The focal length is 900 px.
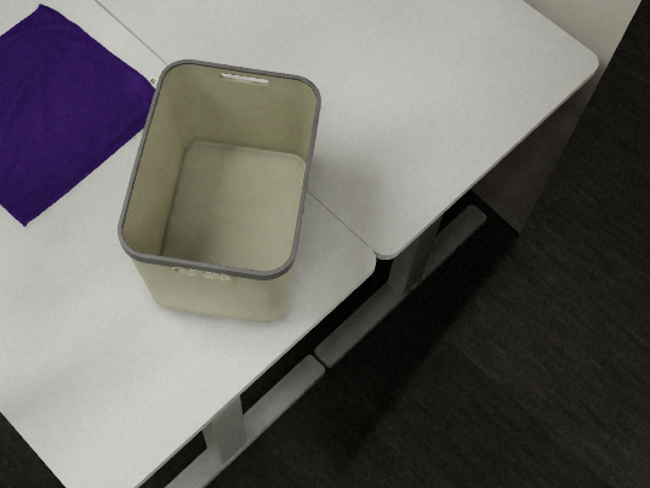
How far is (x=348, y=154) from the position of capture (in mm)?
1563

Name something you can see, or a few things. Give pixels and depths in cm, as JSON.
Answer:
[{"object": "purple towel", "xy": [13, 119], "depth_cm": 156.3}, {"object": "beige plastic storage box", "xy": [209, 148], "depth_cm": 155.2}]

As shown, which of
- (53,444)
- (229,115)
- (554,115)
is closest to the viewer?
(53,444)

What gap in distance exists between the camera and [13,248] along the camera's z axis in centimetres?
145.5

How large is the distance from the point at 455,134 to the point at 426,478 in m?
0.869

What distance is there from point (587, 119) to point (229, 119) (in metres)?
1.376

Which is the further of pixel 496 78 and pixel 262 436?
pixel 262 436

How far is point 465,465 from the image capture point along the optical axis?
207.6 centimetres

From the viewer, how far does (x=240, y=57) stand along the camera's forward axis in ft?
5.404

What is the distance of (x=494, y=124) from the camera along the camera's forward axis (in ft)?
5.267

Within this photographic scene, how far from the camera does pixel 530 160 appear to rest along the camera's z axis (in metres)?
2.088

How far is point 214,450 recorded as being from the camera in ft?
6.422

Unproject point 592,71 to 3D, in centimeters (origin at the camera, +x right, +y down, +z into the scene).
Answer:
(49.5, -32.0, 166.9)

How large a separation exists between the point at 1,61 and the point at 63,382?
24.67 inches

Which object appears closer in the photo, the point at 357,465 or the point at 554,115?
the point at 554,115

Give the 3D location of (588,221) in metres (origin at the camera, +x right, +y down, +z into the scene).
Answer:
(0.699, -0.059, 2.383)

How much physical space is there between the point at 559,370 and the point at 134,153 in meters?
1.203

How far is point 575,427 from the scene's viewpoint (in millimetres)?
2128
